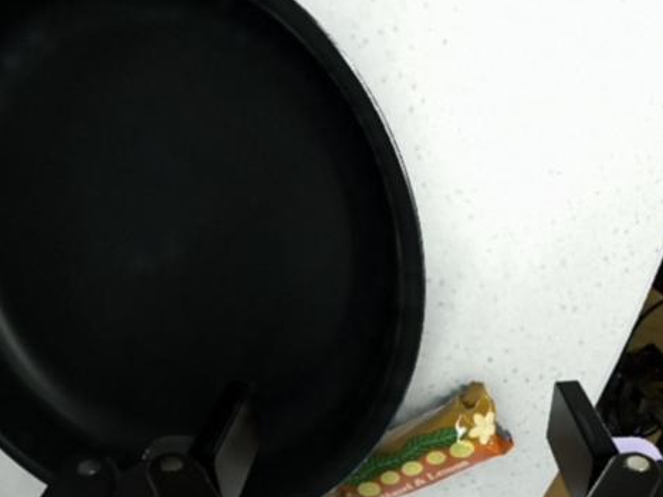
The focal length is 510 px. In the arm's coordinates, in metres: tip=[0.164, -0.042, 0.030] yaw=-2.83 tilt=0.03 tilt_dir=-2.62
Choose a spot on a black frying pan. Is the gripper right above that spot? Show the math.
Black frying pan: at (166, 239)
Going straight down, the gripper lands at: (401, 338)
Gap right in the picture ≈ -0.114 m
Gap up in the picture ≈ 0.023 m
Picture right, in the arm's axes = (cos(yaw), sin(yaw)) = (cos(-2.83), sin(-2.83)) = (-0.952, -0.307)
Picture up, in the arm's axes = (-sin(yaw), cos(yaw)) = (0.307, -0.952)
Move = gap right × picture right + gap up × picture up = -0.114 × (-0.952, -0.307) + 0.023 × (0.307, -0.952) = (0.116, 0.013) m
New position = tip + move = (0.164, -0.042) + (0.116, 0.013) = (0.280, -0.029) m
Distance to move = √(0.116² + 0.013²) = 0.117 m
Lined up (within 0.02 m)? 0.117 ≥ 0.02, so no
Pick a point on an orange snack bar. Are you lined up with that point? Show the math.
Orange snack bar: at (457, 450)
Going straight down, the gripper lands at: (401, 338)
Gap right in the picture ≈ 0.028 m
Gap up in the picture ≈ -0.082 m
Picture right, in the arm's axes = (cos(yaw), sin(yaw)) = (cos(-2.83), sin(-2.83)) = (-0.952, -0.307)
Picture up, in the arm's axes = (-sin(yaw), cos(yaw)) = (0.307, -0.952)
Move = gap right × picture right + gap up × picture up = 0.028 × (-0.952, -0.307) + (-0.082) × (0.307, -0.952) = (-0.052, 0.069) m
New position = tip + move = (0.164, -0.042) + (-0.052, 0.069) = (0.112, 0.027) m
Distance to move = √((-0.052)² + 0.069²) = 0.086 m
Lined up (within 0.02 m)? 0.086 ≥ 0.02, so no
